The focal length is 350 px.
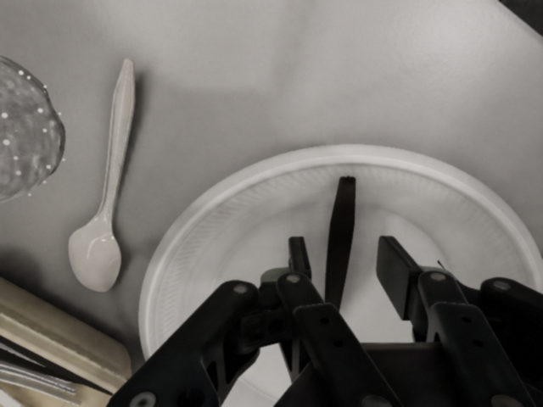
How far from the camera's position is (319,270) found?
0.21 meters

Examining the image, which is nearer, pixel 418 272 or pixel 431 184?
pixel 418 272

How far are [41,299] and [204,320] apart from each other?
16.9 cm

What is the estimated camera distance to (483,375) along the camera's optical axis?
7.4 cm

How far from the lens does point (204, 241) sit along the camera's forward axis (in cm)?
18.2

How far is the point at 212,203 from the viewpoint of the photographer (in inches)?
6.56

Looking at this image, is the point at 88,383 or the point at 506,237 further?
the point at 88,383

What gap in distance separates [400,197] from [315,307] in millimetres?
102

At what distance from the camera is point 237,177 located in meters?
0.16

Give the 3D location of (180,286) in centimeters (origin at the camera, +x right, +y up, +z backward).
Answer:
(-5.1, -4.6, -19.3)

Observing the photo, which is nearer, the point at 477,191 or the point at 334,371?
the point at 334,371

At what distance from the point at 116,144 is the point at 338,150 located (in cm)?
11.4

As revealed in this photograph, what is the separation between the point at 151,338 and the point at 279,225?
9.7 centimetres

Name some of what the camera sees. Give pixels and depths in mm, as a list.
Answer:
- black plastic fork [341, 207]: 170 mm
- white plastic spoon [97, 243]: 194 mm

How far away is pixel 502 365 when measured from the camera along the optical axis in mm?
77

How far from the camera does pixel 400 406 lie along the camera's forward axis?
0.07 m

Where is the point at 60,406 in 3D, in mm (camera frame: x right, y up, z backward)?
(-149, -144, -247)

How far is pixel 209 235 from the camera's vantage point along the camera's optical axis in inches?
7.13
